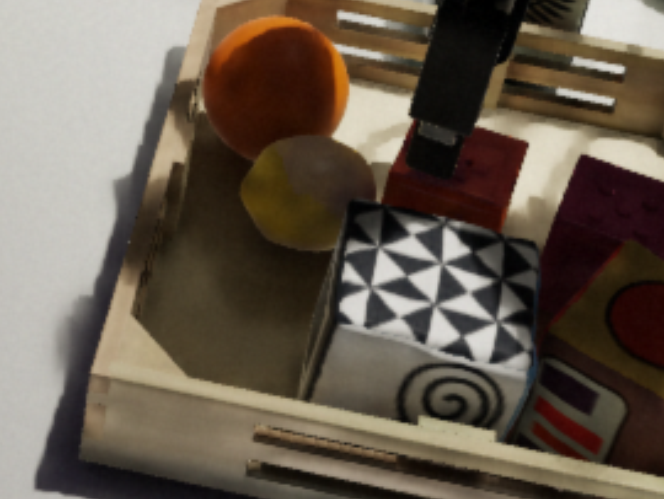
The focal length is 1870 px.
Q: How far does the camera sit from the orange fruit near (279, 62)? Measure in cm. A rough figure will do. Say it as you would aloud.
A: eighty-six centimetres
Q: What is the depth value of the point at (72, 382)? Measure in cm. A rough figure will do. Say it as you would aloud.
A: seventy-nine centimetres
Q: The point at (65, 79) and the point at (72, 382): distance? Measure in cm. A rough figure will do. Say it as you would aloud.
A: twenty-one centimetres
